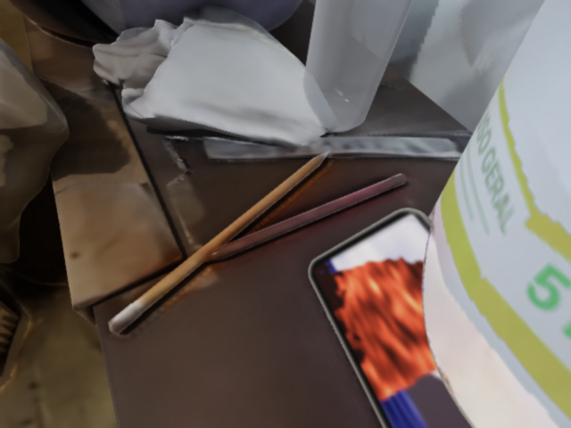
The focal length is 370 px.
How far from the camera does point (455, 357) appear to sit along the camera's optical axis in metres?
0.146

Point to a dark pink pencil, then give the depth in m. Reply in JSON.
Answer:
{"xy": [244, 243], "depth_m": 0.221}

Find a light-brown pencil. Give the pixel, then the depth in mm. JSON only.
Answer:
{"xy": [177, 275], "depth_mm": 203}

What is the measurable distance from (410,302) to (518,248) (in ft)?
0.235

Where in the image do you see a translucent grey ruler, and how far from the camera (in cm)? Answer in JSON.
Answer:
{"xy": [388, 152], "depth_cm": 29.7}

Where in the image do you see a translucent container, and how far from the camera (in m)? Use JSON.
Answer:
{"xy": [343, 101], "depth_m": 0.281}

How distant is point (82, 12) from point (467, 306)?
35.1cm

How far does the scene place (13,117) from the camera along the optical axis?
0.198 metres

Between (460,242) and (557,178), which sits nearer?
(557,178)

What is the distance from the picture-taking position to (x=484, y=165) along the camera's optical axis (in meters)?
0.130

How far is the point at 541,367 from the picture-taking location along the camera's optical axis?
11.0 centimetres

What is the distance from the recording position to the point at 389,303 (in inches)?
7.06

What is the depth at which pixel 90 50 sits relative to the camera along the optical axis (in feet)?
1.133

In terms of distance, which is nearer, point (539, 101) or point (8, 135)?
point (539, 101)

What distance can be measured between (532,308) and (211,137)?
23.8 centimetres

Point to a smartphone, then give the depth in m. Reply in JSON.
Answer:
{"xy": [376, 282], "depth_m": 0.186}

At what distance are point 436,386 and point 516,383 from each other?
0.141 feet

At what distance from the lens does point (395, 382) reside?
0.167m

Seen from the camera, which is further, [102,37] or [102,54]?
[102,37]

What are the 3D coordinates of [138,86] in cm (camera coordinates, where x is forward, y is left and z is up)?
(28.6, 11.3, 9.8)

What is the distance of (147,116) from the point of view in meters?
0.270

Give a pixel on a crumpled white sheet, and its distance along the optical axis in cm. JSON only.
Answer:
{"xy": [197, 85], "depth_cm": 27.0}

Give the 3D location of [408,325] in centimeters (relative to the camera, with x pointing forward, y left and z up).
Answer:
(17.2, -5.7, -5.1)
